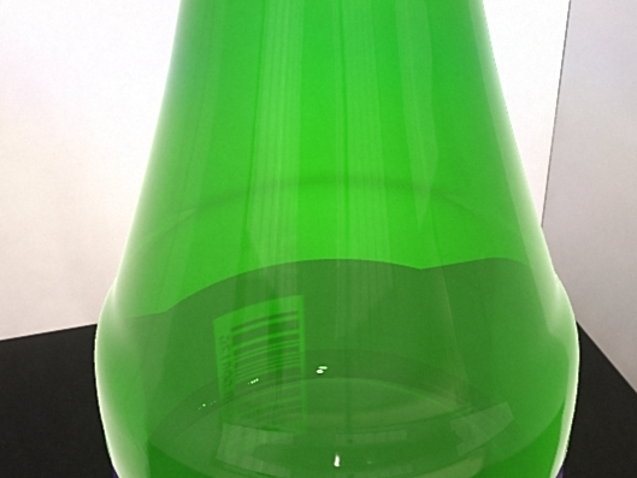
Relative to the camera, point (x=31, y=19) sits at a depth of 31.9 cm.
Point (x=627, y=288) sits 36.1 cm from the camera.
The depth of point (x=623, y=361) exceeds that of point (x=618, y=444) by 4.9 cm.
